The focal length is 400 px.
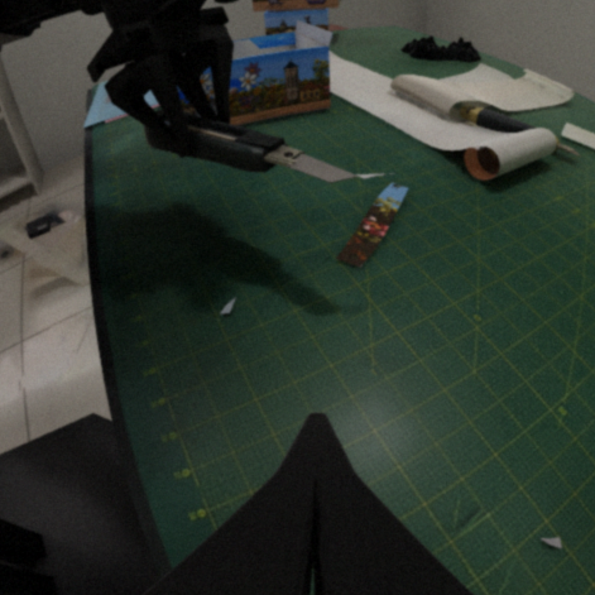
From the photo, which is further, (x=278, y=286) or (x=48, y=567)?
(x=48, y=567)

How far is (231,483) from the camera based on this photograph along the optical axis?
19.7 cm

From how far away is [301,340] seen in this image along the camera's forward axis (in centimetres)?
25.8

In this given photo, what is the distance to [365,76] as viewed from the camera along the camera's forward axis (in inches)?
24.15

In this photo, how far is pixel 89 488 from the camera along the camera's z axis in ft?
2.21

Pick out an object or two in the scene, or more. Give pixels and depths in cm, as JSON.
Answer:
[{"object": "curled white strip", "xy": [516, 95], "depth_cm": 55.6}, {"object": "printed paper strip", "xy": [380, 217], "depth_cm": 33.3}, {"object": "grey black utility knife", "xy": [233, 153], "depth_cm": 25.4}, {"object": "long white strip", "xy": [422, 125], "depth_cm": 46.3}]

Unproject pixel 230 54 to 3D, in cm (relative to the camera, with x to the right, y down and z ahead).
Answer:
(-5.3, -18.5, 26.3)

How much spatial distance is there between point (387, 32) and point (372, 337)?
3.455 ft

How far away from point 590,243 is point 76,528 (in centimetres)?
93.4

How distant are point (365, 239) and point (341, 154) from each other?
6.01 inches

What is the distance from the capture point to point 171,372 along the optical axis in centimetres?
24.8

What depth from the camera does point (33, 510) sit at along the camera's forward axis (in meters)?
0.63

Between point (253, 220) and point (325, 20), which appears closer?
point (253, 220)

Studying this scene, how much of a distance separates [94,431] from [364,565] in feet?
2.91

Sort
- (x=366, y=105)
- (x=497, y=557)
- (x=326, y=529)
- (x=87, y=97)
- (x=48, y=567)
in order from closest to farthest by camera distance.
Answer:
(x=326, y=529) < (x=497, y=557) < (x=366, y=105) < (x=48, y=567) < (x=87, y=97)

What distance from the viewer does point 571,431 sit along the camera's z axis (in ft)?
0.63

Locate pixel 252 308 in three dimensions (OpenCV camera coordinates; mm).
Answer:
(-32, 8, 279)

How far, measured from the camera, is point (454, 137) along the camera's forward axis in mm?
439
